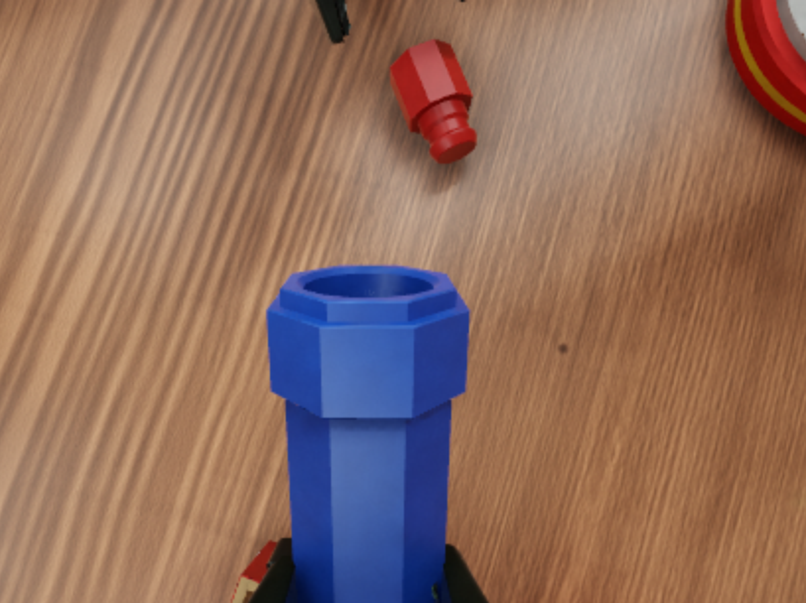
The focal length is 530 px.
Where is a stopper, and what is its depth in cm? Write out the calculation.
Position in the image: (442, 105)
Edge pixels: (413, 45), (459, 159)
Size in the image = √((459 − 413)² + (159 − 45)²) = 123 px
Real size ≈ 4.8 cm
Distance = focal length × real size ÷ size in the image = 530 × 4.8 ÷ 123 = 20.7 cm
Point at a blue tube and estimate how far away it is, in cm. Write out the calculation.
Position in the image: (365, 473)
Edge pixels: (287, 448), (448, 448)
Size in the image = 448 − 287 = 161 px
Real size ≈ 2.6 cm
Distance = focal length × real size ÷ size in the image = 530 × 2.6 ÷ 161 = 8.6 cm
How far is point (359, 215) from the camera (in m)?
0.23
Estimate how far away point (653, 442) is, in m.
0.21
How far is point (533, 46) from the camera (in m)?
0.24
